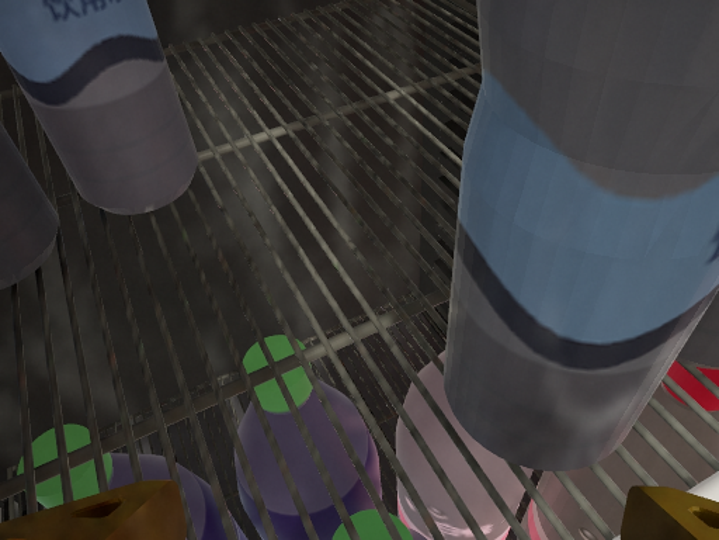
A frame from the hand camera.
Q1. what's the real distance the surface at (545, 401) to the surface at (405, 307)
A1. ~86 mm

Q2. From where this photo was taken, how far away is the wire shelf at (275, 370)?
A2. Depth: 185 mm.

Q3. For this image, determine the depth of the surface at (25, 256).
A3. The depth is 214 mm.

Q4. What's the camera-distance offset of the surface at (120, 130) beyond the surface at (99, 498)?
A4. It's 130 mm deeper.

